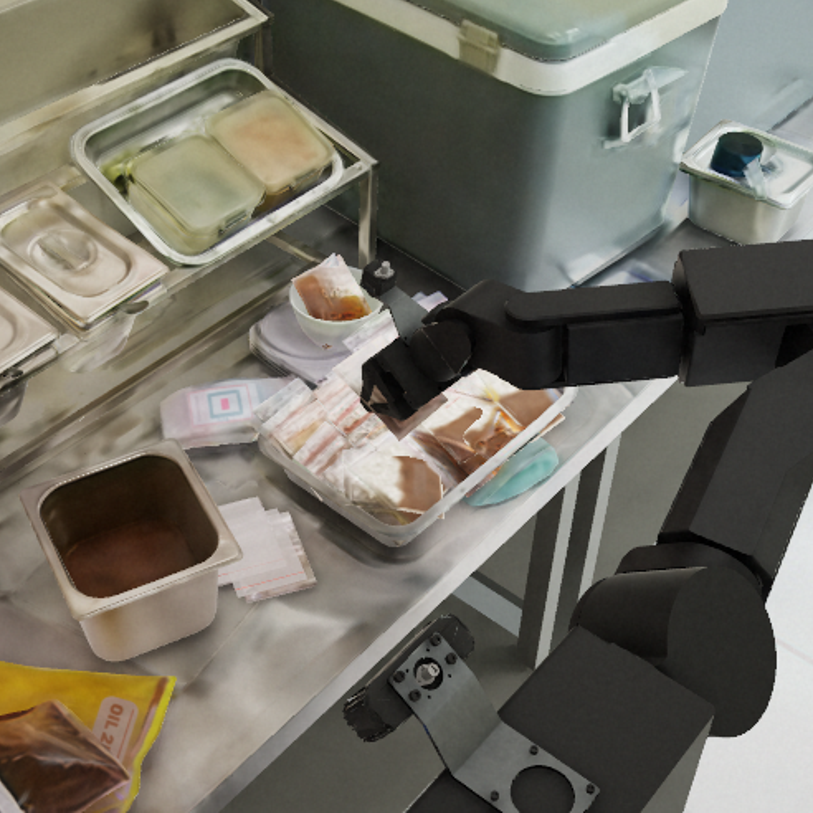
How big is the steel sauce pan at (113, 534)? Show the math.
Physical size ~ 18.3 cm
Opposite edges: (102, 461), (180, 637)
Apparent size = sqrt((180 - 102)**2 + (637 - 461)**2) = 193 px
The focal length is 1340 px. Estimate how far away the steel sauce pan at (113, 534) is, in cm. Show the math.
Depth = focal length * physical size / apparent size = 1340 * 18.3 / 193 = 127.1 cm
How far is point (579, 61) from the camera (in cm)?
142.7
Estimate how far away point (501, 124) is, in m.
1.49
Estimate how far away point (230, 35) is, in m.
1.47
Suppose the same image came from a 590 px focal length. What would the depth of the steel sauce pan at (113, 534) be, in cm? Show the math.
Depth = focal length * physical size / apparent size = 590 * 18.3 / 193 = 55.9 cm
